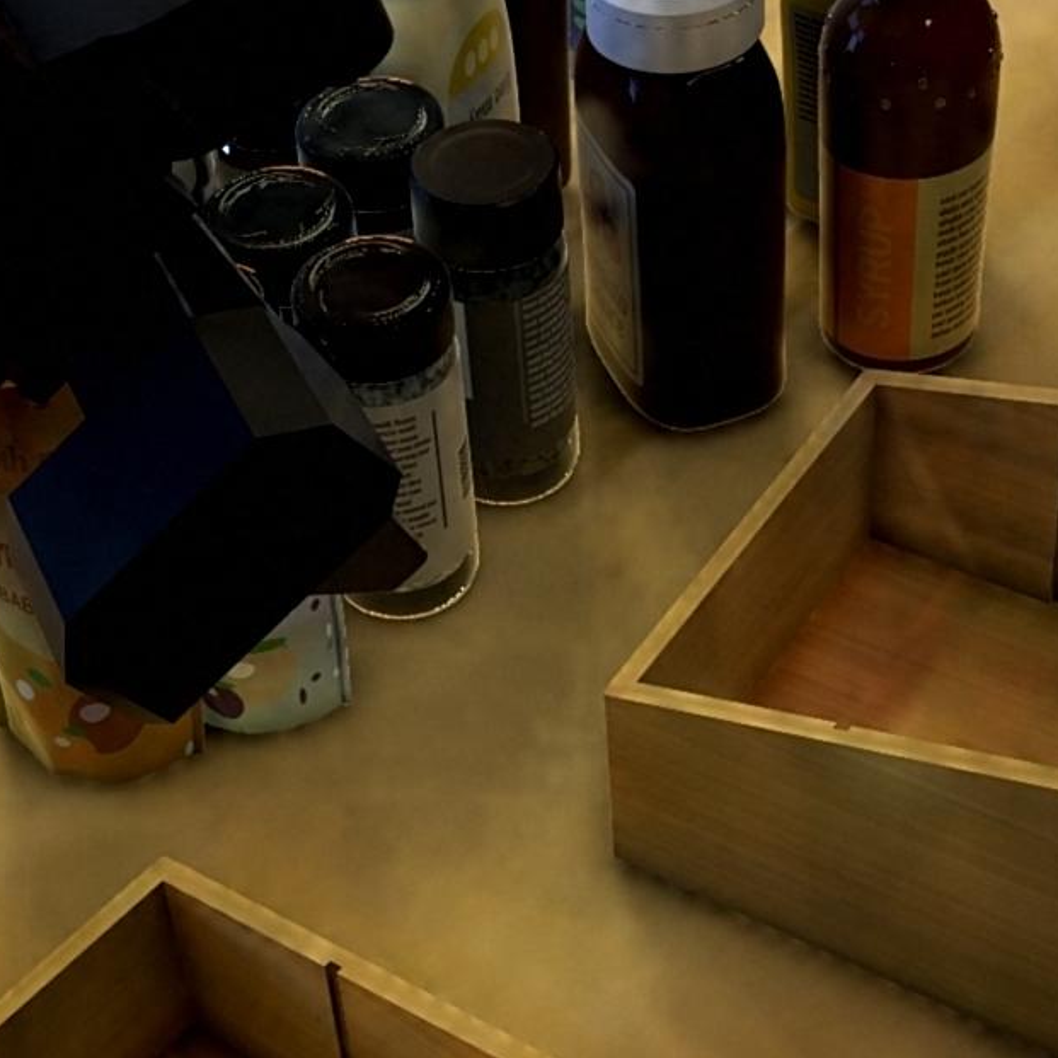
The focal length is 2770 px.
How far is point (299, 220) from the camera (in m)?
0.788
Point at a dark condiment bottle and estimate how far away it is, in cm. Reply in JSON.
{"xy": [718, 179], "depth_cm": 80.5}
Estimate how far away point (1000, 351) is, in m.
0.886
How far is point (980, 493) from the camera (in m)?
0.784
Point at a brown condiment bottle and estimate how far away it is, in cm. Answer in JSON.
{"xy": [888, 215], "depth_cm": 83.4}
